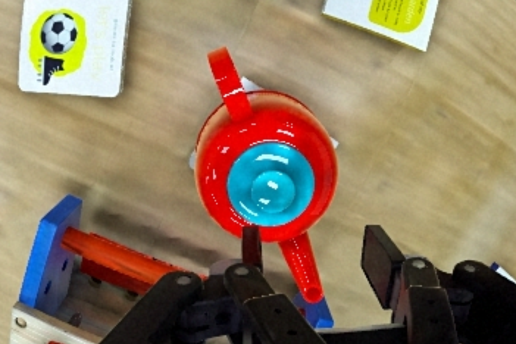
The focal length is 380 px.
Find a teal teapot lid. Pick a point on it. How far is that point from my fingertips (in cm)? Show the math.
Where the fingertips would meet: pixel (310, 241), depth ≈ 16.8 cm
Teal teapot lid: pixel (271, 172), depth ≈ 22.7 cm
Forward = object depth - fingertip depth = 22.7 - 16.8 = 5.9 cm
Right of the fingertips ≈ -1.3 cm
Down from the fingertips ≈ -3.1 cm
Distance = √(forward² + right² + down²) = √(5.9² + (-1.3)² + (-3.1)²) = 6.8 cm
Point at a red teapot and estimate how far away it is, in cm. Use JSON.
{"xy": [240, 108], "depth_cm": 22.7}
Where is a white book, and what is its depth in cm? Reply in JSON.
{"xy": [61, 43], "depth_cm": 29.3}
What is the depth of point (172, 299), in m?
0.103
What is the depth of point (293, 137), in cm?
23.6
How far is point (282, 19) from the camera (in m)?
0.305
